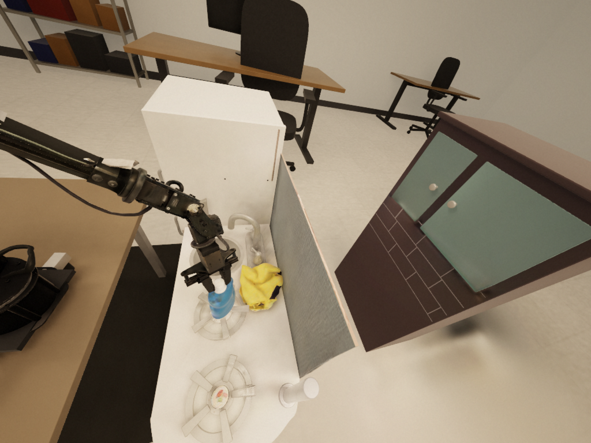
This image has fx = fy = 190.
range to the sushi roll toy at 222,395 = 38cm
range to the spout at 246,218 = 54cm
range to the spot at 182,136 = 46cm
range to the blue detergent bottle at 221,301 = 39cm
range to the yellow cloth at 255,281 = 55cm
range to the spot at 159,124 = 43cm
